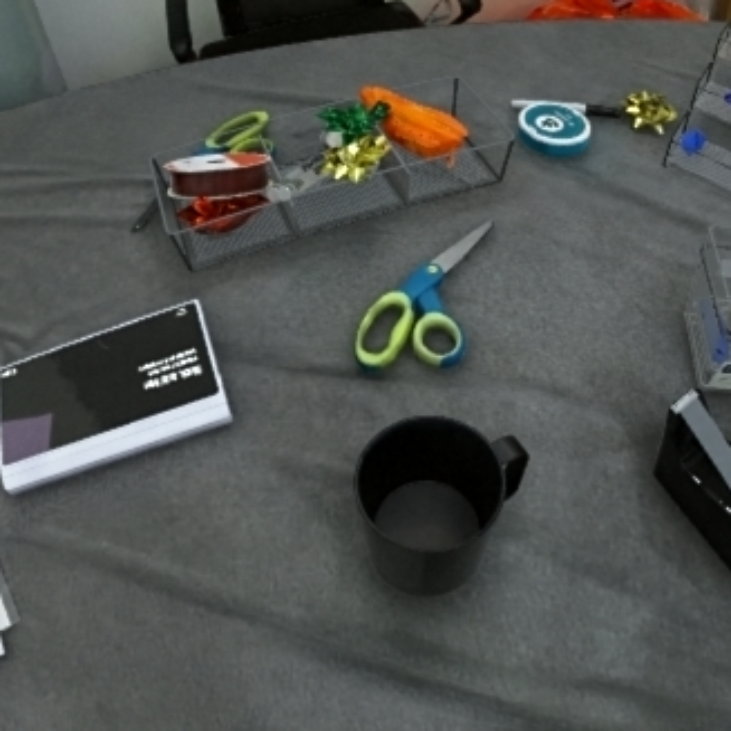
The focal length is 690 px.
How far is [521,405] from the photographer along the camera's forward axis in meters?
0.516

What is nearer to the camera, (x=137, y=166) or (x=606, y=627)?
(x=606, y=627)

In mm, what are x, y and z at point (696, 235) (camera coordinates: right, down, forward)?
(323, -129, 615)

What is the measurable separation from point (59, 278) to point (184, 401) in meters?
0.228

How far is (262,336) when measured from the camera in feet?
1.867

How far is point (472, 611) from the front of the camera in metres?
0.426

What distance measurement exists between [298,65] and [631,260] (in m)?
0.488

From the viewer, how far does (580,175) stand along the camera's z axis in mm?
670

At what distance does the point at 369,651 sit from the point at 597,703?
15.1cm

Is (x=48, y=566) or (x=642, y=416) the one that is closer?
(x=48, y=566)

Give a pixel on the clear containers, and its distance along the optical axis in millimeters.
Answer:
(727, 155), 679 millimeters

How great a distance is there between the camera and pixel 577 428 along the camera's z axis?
501mm

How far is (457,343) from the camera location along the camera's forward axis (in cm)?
53.8

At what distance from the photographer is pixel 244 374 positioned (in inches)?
21.52

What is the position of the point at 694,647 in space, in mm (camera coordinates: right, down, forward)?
(219, 184, 397)

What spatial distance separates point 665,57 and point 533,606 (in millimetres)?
761

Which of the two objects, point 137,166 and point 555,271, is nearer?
point 555,271

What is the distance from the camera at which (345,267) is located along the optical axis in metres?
0.609

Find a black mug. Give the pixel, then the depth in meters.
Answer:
(401,488), 0.445 meters
